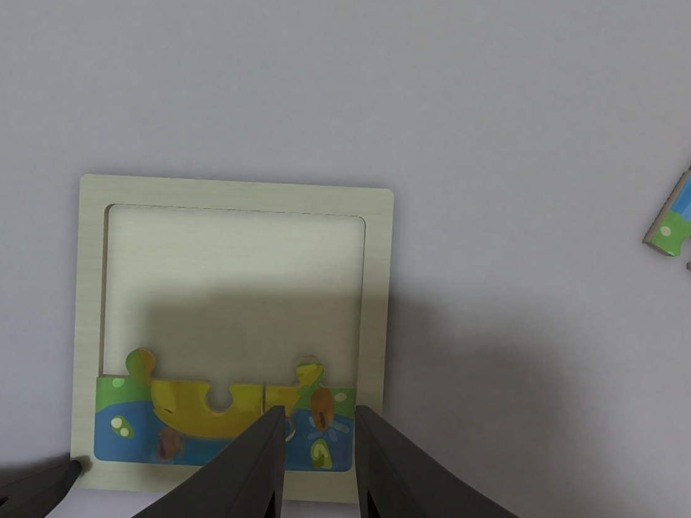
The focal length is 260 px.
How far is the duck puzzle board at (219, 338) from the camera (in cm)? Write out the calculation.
Physical size ≈ 10.7 cm
Edges: (74, 331), (385, 346)
Apparent size = sqrt((385 - 74)^2 + (346 - 331)^2) = 311 px
Distance = focal length * physical size / apparent size = 260 * 10.7 / 311 = 8.9 cm
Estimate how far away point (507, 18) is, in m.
0.091
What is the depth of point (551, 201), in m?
0.092
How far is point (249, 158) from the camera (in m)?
0.092
